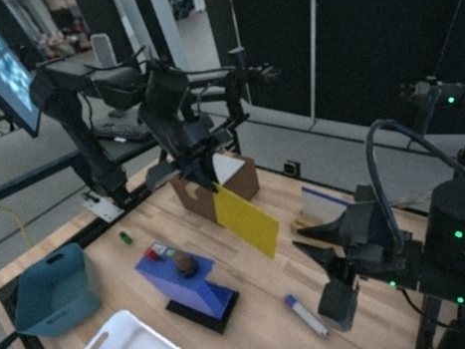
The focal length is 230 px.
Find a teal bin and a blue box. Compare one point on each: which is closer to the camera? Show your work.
Teal bin: at (50, 287), depth ≈ 62.0 cm
Blue box: at (199, 300), depth ≈ 40.5 cm
Depths: 40.5 < 62.0
Closer to the camera: blue box
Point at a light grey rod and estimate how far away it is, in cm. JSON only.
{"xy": [322, 329], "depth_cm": 43.9}
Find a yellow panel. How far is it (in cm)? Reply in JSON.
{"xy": [243, 226], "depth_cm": 46.8}
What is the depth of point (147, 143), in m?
1.062
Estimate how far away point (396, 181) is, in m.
1.859
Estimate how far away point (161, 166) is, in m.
0.379
